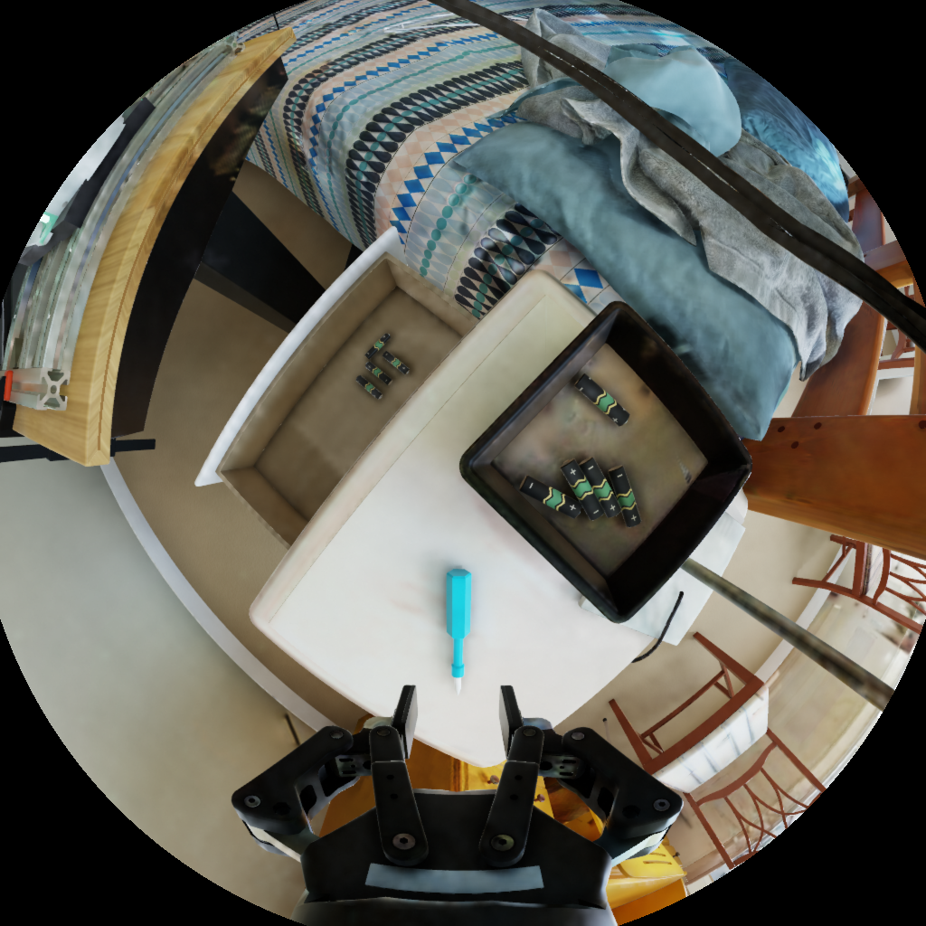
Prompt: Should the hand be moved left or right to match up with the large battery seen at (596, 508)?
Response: right

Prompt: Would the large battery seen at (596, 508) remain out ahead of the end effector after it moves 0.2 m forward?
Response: no

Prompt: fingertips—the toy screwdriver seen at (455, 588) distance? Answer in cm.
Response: about 12.4 cm

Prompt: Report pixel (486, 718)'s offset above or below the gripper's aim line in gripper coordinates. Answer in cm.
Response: down: 15.0 cm

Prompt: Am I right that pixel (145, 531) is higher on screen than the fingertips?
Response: yes

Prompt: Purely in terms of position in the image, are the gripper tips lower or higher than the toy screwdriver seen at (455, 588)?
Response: lower

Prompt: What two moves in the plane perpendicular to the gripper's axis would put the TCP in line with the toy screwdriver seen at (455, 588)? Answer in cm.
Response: left: 0.4 cm / up: 2.8 cm

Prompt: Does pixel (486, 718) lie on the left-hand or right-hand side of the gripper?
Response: right

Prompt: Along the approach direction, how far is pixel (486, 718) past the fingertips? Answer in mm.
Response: about 168 mm

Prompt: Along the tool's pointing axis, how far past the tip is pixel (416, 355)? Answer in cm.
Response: about 26.4 cm

